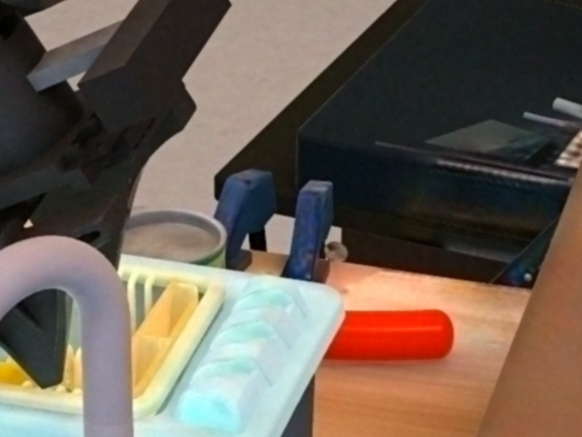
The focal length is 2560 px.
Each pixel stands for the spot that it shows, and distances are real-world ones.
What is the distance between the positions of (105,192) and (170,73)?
0.130 m

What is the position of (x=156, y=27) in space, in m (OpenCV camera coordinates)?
(-0.055, -0.078, 1.040)

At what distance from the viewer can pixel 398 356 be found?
1.344 meters

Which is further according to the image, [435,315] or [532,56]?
[532,56]

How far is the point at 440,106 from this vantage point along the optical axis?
5.757 feet

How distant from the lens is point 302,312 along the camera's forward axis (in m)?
1.229

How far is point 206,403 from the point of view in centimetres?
113.9

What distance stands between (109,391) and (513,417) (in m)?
0.244

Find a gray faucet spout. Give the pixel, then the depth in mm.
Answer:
(19, 259), 900 mm

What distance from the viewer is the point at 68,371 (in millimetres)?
1226

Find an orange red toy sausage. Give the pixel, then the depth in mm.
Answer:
[389, 342], 1340 mm

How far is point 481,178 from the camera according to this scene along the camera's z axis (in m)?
1.667

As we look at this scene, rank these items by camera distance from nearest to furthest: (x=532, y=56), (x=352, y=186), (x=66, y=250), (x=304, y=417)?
(x=66, y=250) < (x=304, y=417) < (x=352, y=186) < (x=532, y=56)

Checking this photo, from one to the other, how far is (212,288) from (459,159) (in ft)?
1.545

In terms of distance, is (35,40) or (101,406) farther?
(35,40)

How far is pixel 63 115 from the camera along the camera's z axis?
3.574 feet

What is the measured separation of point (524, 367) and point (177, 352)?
16.0cm

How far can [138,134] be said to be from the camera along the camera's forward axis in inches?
43.05

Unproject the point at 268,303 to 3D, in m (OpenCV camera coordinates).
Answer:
(-0.011, 0.041, 1.219)
